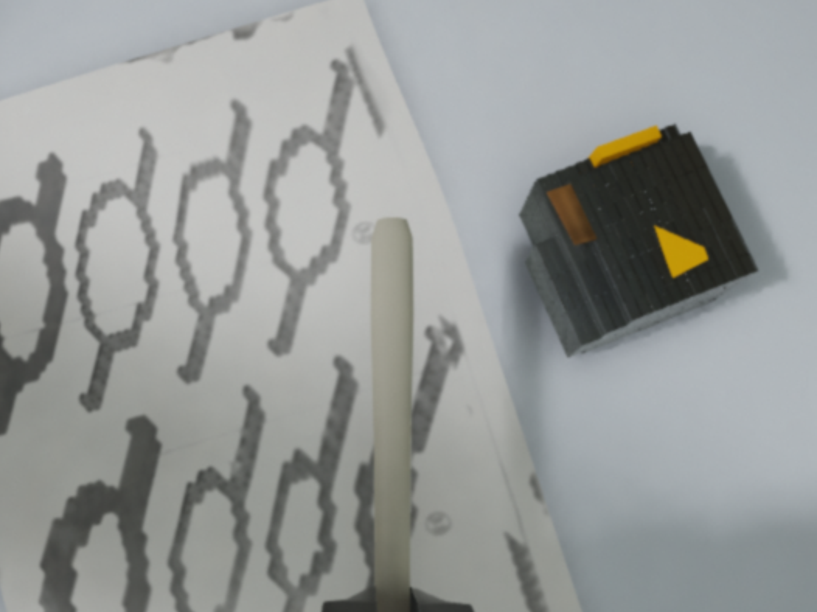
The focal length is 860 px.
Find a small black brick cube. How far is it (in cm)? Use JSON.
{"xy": [583, 190], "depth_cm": 27.2}
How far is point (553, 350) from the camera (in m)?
0.304
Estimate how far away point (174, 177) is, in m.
0.313
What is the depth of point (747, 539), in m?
0.292
